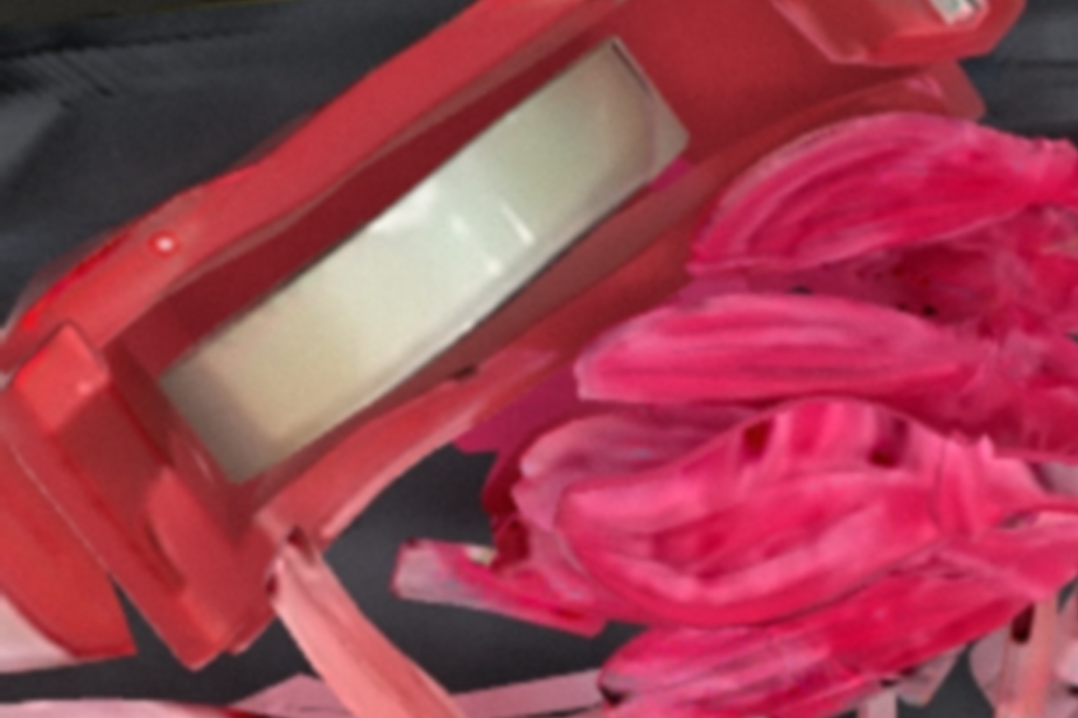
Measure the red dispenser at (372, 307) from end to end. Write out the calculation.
Physical size ≈ 9.4 cm
Edges: (199, 437), (661, 94)
Size in the image = sqrt((661 - 199)^2 + (437 - 94)^2) = 575 px
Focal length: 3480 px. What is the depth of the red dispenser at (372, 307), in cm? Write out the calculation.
Distance from the camera = focal length * physical size / size in the image = 3480 * 9.4 / 575 = 56.9 cm
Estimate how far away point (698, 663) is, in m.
0.578
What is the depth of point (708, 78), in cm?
62.0
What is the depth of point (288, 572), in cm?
52.9
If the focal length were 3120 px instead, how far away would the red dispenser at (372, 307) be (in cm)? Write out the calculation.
Distance from the camera = focal length * physical size / size in the image = 3120 * 9.4 / 575 = 51.0 cm
